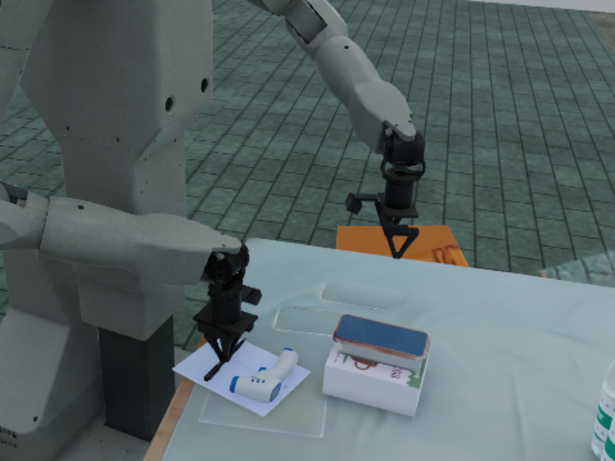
> Find the depth of the blue phone at (388, 333). In m, please. Tell me briefly.
Roughly 1.38 m.
> Estimate how far from the lens the spot at (96, 156) is. In m, please. Tell me briefly.
It's about 1.29 m away.
> Distance from camera to the spot at (285, 362): does it exceed 0.7 m? Answer yes or no.
Yes
> Looking at this photo, what's the depth of the spot at (171, 229)? In m, please. Tell me briefly.
1.25 m, roughly.
> Along the viewing direction, how far away is the spot at (342, 94)? In m, please. Tell me briefly.
1.53 m.
> what depth is the spot at (131, 379) at
In m, please. Tell me briefly.
1.56 m from the camera.
> What depth would a depth sensor at the camera report for the spot at (155, 348)? In m, please. Tell me briefly.
The spot at (155, 348) sits about 1.55 m away.
> Estimate how far from the lens the spot at (224, 289) is. In m, please. Tell me briefly.
It's about 1.36 m away.
